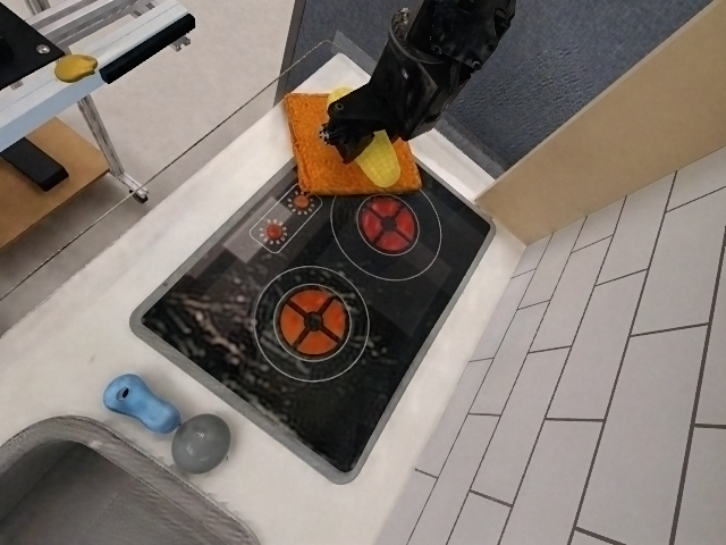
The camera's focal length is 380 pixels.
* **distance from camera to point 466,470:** 23.5 centimetres
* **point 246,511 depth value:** 24.3 centimetres
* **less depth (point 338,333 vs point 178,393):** point 178,393
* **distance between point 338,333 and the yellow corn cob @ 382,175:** 12.6 centimetres
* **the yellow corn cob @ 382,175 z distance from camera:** 29.0 centimetres
